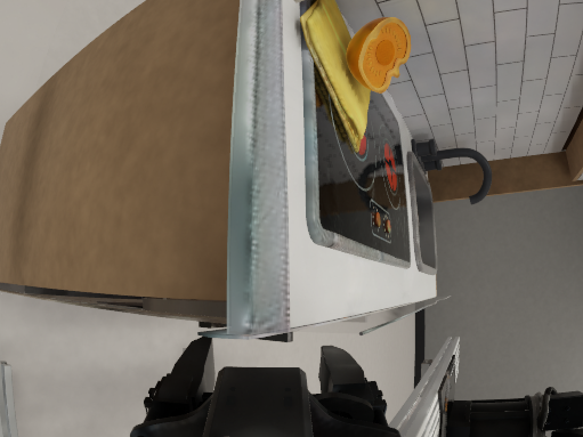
Q: In this picture, how far from the camera is the orange halved toy at pixel x=393, y=45, in centimetres?
A: 23.8 centimetres.
Q: Quick one: depth of the spot at pixel x=183, y=420, in centimetres?
A: Around 10.7 centimetres.
Q: Let me know the depth of the spot at pixel x=320, y=197. Report lengths in centimetres.
A: 19.4 centimetres or so.
Q: Kindly provide the distance between the orange halved toy at pixel x=393, y=45 and the spot at pixel x=575, y=35. Report lengths in centimetres.
A: Close to 26.0 centimetres.
Q: The spot at pixel x=213, y=137 further away than the spot at pixel x=567, y=164? Reply YES or NO.
A: NO
Q: From where the camera is, is the spot at pixel x=177, y=436 the more distant one compared to the yellow folded cloth at pixel x=326, y=34? Reply YES or NO.
A: NO
Q: Measure how much further back the spot at pixel x=575, y=35 is relative to the spot at pixel x=202, y=103. Report lengths in centimetres.
A: About 8.2 centimetres.
